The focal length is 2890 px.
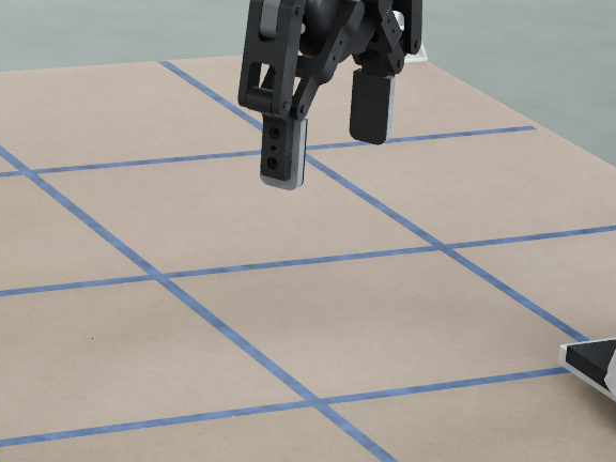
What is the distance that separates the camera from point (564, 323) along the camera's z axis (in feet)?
6.82

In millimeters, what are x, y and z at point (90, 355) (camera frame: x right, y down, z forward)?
(-147, 84, 1948)

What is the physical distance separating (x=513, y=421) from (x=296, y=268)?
29.7cm

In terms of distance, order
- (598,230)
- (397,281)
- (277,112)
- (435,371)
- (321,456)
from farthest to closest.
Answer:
(598,230) → (397,281) → (435,371) → (321,456) → (277,112)

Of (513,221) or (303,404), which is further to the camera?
(513,221)

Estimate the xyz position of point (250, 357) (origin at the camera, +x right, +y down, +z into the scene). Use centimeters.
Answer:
(-3.9, 8.6, 196.8)

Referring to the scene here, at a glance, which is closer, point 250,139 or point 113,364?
point 113,364

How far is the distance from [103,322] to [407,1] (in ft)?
1.82

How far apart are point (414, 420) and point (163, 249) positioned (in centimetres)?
34.0

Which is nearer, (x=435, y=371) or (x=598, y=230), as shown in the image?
(x=435, y=371)

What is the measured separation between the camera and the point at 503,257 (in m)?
2.20

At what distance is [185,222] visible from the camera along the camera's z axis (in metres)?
2.22

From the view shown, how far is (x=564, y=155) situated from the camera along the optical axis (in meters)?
2.46

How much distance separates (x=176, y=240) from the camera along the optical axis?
2.18m

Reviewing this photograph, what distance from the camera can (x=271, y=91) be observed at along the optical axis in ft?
4.68

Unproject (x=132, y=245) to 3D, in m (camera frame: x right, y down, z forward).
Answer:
(-0.131, 0.011, 2.160)

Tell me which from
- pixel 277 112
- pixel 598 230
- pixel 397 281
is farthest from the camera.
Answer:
pixel 598 230

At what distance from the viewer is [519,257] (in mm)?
2205

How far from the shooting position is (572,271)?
7.170 feet

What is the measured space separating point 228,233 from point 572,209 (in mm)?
301

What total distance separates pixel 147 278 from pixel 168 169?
256mm

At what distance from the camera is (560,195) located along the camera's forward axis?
235.6 centimetres

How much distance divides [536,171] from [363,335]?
0.43 m
